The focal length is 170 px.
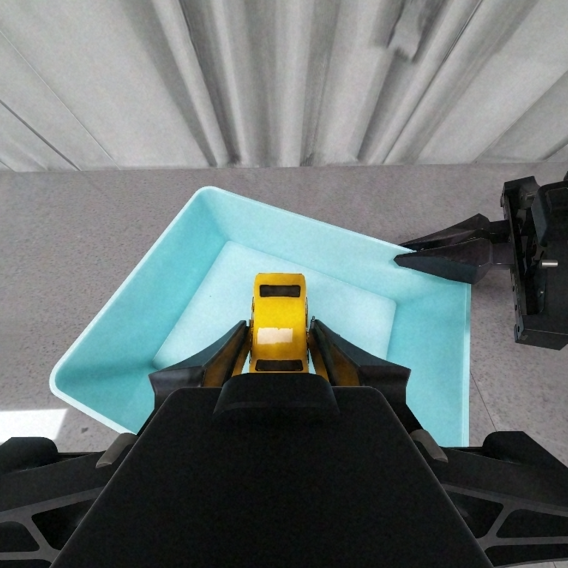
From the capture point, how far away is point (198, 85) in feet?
0.93

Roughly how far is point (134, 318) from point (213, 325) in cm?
9.0

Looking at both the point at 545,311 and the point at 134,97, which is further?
the point at 134,97

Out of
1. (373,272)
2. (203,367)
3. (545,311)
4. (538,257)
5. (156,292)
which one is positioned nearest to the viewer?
(203,367)

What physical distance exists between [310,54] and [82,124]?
41.4 cm

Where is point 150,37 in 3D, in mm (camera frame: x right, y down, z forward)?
(-186, -344, 237)

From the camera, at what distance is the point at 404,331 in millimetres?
221

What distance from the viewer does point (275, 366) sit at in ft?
0.38

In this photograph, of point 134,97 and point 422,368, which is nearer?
point 422,368

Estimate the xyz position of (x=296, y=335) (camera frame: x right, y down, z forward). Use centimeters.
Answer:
(0.8, 3.4, 11.4)

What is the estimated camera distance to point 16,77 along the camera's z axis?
25.8 cm

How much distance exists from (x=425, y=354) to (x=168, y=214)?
0.46m

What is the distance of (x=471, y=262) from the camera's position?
0.14 metres

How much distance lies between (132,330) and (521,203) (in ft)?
1.29

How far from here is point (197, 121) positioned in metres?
0.32

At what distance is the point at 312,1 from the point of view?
0.705 ft

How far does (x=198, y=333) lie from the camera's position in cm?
24.4
